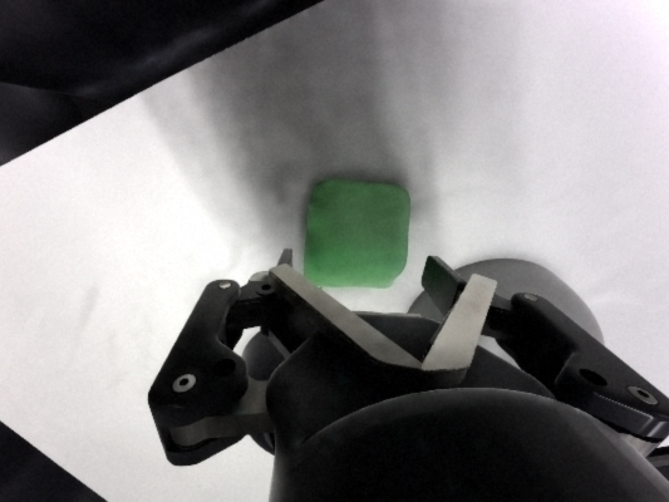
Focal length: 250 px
How far is the green rounded square block at <335, 254> from me, looking through this camera in cm? No need to be exact.
18
How far is the surface at <23, 123> from me, looking through this camera in cm? No need to be exact.
63
How far is the surface at <48, 390> from me, looking through this camera in cm? No need to be exact.
30
How far is the surface at <35, 240> from me, looking through this camera in cm? No need to be exact.
21
How far is the surface at <127, 48> from me, looking through this camera in cm? No need to be exact.
17
How far is the surface at <60, 224> from me, looking through this camera in cm? No need to be exact.
21
What's the distance from my viewpoint to the surface at <318, 45> in cm? No need to be exact.
17
